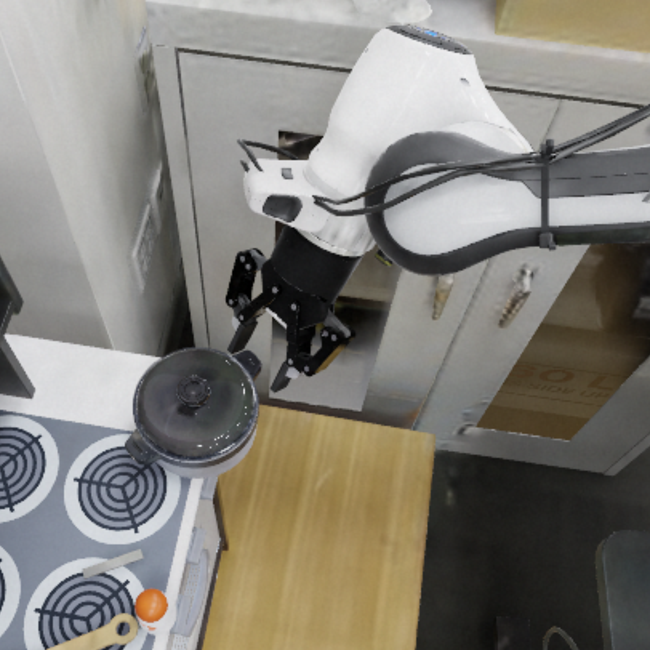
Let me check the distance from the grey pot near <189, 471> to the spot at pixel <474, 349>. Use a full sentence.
The grey pot near <189, 471> and the spot at pixel <474, 349> are 722 mm apart.
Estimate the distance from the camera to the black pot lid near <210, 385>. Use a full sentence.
The black pot lid near <210, 385> sits 756 mm from the camera.
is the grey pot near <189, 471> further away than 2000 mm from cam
No
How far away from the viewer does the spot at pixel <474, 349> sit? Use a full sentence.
From the lens, the spot at pixel <474, 349> is about 1355 mm away.
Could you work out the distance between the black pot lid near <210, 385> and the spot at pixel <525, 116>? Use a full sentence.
In the real scene, the black pot lid near <210, 385> and the spot at pixel <525, 116> are separated by 470 mm, point to point.
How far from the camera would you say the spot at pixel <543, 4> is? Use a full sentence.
Seen from the camera, the spot at pixel <543, 4> lies at a depth of 804 mm.
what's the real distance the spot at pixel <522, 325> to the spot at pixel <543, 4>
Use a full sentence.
The real-world distance between the spot at pixel <522, 325> and the spot at pixel <543, 4> is approximately 575 mm.
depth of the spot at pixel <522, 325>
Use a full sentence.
Along the camera's viewing axis, the spot at pixel <522, 325> is 1274 mm out.
